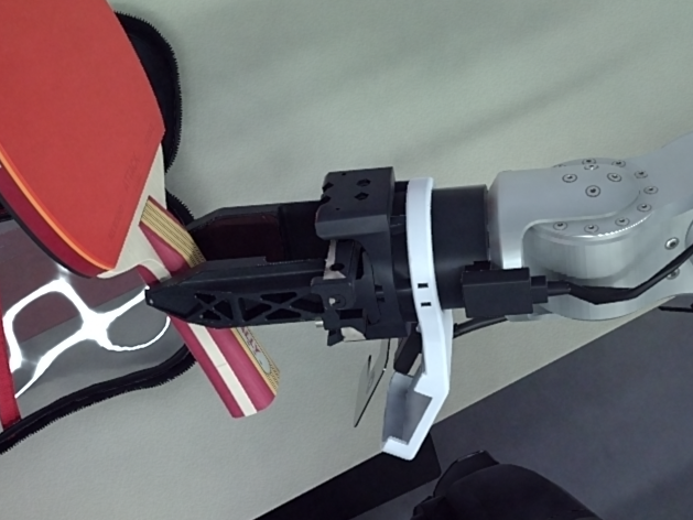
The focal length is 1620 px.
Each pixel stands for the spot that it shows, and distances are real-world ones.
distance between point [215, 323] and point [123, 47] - 13 centimetres
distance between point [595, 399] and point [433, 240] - 109 centimetres
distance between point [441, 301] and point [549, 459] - 106 centimetres
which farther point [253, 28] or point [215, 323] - Point [253, 28]
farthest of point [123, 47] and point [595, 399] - Point [595, 399]
